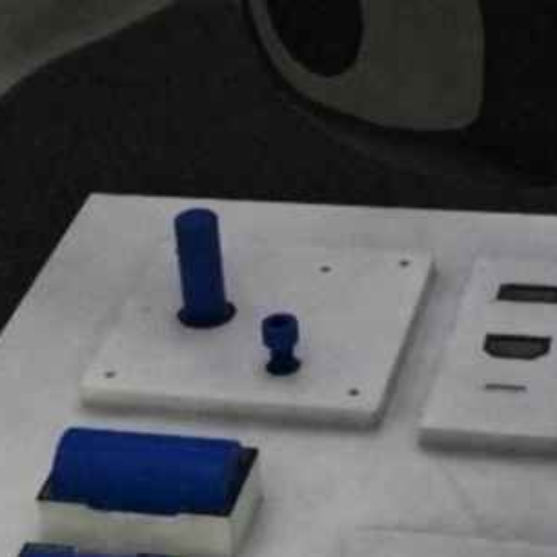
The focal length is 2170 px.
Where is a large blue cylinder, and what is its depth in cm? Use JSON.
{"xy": [84, 466], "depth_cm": 70.5}
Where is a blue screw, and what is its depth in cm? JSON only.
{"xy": [277, 328], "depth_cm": 76.5}
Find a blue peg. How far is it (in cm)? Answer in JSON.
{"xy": [204, 230], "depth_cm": 78.5}
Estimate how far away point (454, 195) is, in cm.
90.0
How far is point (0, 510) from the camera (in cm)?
74.0
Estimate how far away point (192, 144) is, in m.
0.96
